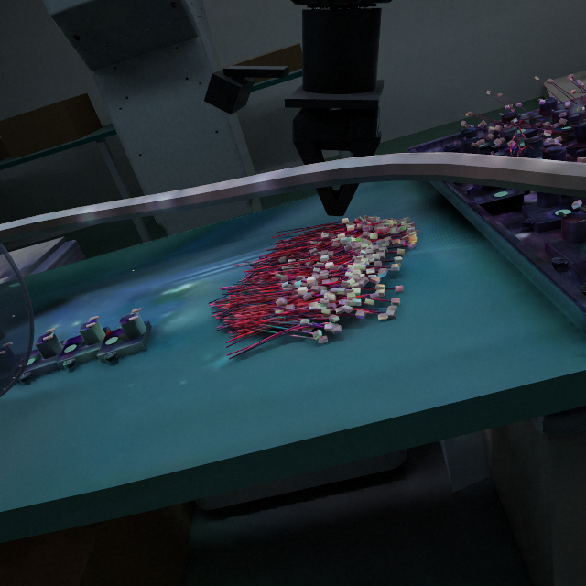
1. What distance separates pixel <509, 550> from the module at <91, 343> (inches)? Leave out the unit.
33.5
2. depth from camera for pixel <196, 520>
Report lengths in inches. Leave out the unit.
44.1
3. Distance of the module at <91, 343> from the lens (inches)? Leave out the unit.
15.1
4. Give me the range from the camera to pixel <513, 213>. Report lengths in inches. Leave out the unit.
14.8
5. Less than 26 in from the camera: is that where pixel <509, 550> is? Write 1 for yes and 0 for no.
0
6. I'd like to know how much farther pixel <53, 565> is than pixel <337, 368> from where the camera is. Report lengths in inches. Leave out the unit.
17.9
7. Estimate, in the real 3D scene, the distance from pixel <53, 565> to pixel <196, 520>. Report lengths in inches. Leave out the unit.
16.6
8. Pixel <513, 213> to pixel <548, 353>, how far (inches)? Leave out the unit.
6.5
